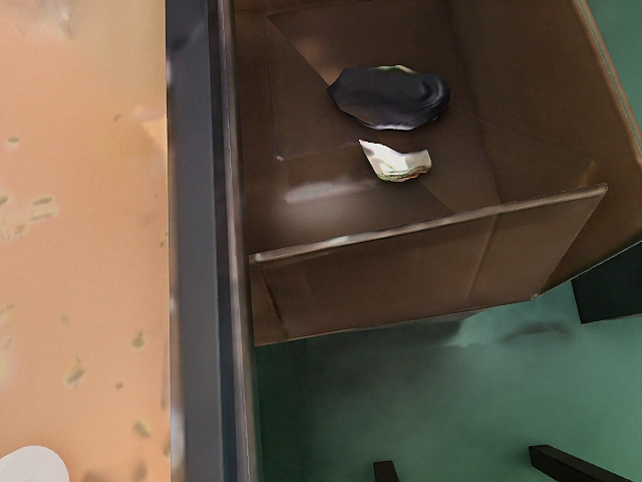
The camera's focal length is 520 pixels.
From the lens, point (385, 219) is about 49.9 cm away.
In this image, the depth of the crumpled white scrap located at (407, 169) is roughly 47.5 cm.
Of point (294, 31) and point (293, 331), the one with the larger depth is point (294, 31).
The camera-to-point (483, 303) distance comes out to 45.8 cm.
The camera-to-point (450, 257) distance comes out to 36.1 cm.
